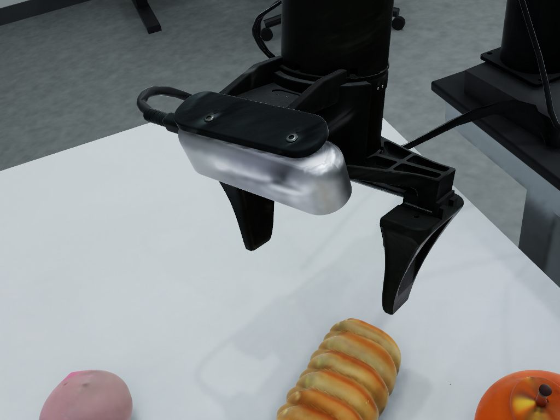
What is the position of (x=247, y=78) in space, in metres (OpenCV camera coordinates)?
(-0.016, -0.065, 0.290)

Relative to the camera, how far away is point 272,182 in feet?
0.83

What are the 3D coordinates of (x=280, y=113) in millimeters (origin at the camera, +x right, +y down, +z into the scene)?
(0, -42, 258)

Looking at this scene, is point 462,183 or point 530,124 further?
point 462,183

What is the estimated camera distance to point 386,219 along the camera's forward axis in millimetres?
298

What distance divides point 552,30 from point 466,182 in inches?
49.75

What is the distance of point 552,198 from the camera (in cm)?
52.7

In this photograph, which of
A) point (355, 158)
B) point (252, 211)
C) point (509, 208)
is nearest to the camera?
point (355, 158)

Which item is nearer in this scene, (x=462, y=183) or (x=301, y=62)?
(x=301, y=62)

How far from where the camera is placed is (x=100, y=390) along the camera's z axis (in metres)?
0.43

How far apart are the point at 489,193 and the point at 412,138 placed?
36.0 cm

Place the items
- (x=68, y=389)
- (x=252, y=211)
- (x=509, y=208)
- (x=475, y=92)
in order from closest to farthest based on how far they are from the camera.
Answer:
(x=252, y=211)
(x=68, y=389)
(x=475, y=92)
(x=509, y=208)

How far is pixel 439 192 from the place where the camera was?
0.970 ft

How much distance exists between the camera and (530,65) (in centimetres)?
55.3

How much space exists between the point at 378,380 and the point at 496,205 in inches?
53.06

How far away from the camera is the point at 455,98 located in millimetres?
607

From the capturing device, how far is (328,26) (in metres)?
0.28

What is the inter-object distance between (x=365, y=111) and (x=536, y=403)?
0.20 m

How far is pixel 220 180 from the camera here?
0.923 ft

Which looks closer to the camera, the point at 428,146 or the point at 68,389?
the point at 68,389

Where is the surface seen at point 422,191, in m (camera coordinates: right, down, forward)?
(0.072, -0.010, 0.298)

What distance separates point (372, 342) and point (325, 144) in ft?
0.80

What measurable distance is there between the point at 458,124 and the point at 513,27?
12.2 cm
